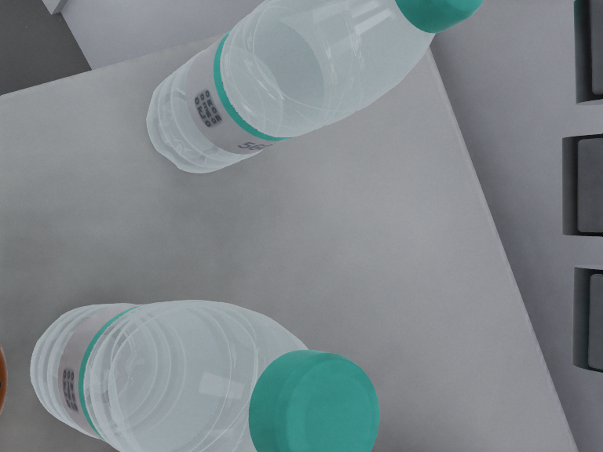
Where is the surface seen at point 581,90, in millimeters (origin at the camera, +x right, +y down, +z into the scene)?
(78, -38, 175)

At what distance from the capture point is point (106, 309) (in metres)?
0.28

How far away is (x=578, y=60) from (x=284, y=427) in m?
0.13

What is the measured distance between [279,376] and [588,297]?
0.09 metres

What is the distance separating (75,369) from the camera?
0.25 metres

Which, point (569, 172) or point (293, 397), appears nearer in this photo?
point (293, 397)

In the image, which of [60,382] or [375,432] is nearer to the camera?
[375,432]

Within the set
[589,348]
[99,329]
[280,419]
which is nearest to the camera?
[280,419]

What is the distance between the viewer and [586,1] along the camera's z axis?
17.1cm

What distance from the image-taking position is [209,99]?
30.0cm

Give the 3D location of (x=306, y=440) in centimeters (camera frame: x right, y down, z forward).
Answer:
(0.1, 5.2, 15.2)

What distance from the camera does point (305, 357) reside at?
163 mm

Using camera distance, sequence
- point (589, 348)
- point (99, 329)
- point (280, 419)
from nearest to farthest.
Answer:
point (280, 419) → point (589, 348) → point (99, 329)

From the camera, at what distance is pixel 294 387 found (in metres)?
0.15

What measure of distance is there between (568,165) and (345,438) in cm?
10.0

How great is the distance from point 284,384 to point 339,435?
1.9 cm

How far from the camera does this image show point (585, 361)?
0.18 m

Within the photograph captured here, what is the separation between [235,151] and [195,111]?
0.095ft

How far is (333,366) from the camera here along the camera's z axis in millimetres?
160

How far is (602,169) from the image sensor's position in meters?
0.17

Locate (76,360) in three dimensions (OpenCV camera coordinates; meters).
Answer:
(-0.090, 0.054, 0.250)

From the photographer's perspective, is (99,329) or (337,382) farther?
(99,329)
